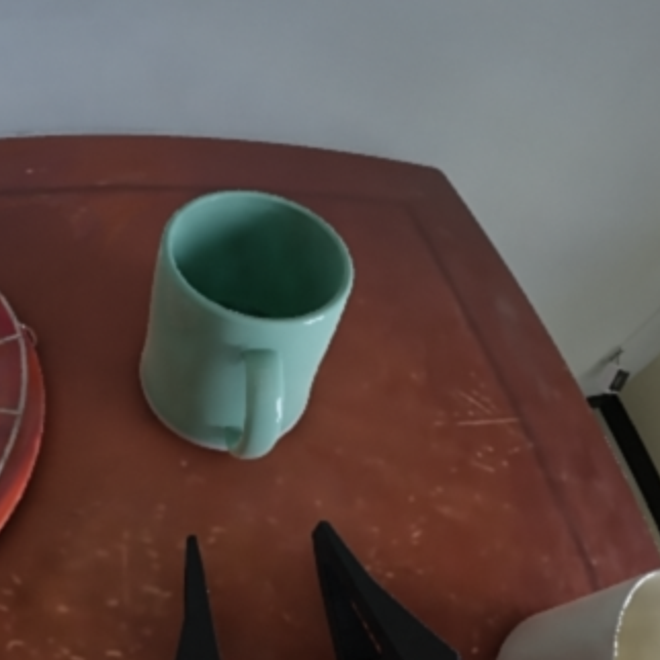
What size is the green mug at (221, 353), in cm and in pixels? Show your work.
Physical size ≈ 12.9 cm
Endpoints: (189, 440), (280, 197)
Apparent size = √((280 − 189)² + (440 − 197)²) = 259 px
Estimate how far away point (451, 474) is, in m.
0.287
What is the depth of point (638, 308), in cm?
106.2
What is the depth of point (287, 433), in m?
0.265
